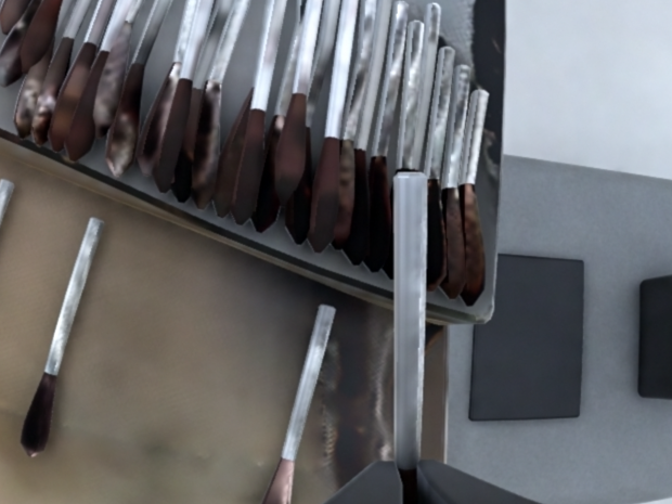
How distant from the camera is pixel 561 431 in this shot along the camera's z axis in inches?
27.97

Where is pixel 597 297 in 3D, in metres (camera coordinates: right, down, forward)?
(0.331, 0.065, 0.743)

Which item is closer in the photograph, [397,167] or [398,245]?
[398,245]

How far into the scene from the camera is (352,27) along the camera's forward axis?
12.6 cm

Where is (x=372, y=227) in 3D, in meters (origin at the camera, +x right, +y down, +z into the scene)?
(0.007, -0.005, 0.121)

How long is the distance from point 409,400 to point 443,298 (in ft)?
0.184

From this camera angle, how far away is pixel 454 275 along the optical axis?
0.122 m

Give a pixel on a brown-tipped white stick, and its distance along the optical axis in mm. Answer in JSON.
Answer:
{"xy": [119, 61], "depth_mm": 114}

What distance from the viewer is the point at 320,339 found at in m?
0.140

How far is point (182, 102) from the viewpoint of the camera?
11.5 cm

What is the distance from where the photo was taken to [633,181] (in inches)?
30.78

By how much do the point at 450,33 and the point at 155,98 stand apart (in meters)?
0.068

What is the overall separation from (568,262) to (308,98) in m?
0.679

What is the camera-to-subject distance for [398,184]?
0.224 feet

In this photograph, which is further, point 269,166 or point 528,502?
point 269,166

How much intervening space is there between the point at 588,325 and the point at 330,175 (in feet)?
2.300

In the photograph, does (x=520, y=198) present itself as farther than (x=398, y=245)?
Yes

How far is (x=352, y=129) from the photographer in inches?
4.89
